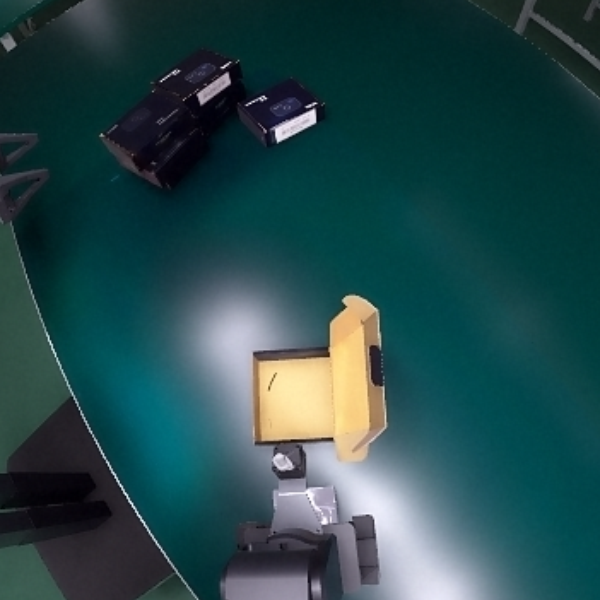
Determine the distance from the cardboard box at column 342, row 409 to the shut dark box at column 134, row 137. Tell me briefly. Best guess: 18.2 in.
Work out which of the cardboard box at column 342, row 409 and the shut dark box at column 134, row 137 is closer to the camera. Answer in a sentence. That would be the cardboard box.
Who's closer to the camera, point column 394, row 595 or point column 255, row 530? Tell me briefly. point column 255, row 530
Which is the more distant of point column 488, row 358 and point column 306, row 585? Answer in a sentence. Point column 488, row 358 is the more distant one.
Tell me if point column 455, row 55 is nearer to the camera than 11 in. No.
